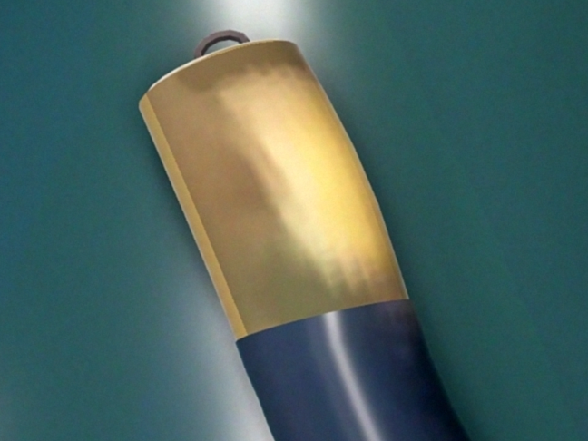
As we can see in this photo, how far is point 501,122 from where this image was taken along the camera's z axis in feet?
0.662

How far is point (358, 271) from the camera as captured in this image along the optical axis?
172mm

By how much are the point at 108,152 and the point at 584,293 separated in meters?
0.092

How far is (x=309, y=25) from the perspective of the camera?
0.673 feet

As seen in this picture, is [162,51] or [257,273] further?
[162,51]

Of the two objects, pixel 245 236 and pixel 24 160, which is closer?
pixel 245 236

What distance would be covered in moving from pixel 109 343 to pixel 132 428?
1.5cm

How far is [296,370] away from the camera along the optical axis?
0.169 m

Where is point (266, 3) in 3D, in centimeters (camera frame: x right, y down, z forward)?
(-0.5, -4.2, 20.6)

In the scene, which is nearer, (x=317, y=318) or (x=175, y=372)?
(x=317, y=318)

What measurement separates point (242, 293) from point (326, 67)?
53 millimetres

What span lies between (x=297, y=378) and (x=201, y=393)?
0.028 metres

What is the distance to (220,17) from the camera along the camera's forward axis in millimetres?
205

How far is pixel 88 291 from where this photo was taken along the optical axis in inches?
7.62

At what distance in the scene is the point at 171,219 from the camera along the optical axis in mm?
197

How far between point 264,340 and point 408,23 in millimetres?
72

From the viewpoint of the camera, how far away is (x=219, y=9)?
20.5cm

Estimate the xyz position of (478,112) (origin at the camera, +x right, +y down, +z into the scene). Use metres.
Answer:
(0.035, -0.021, 0.202)

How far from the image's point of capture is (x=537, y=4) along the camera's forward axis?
0.207 m

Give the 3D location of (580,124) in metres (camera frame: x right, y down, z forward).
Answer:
(0.055, -0.018, 0.202)
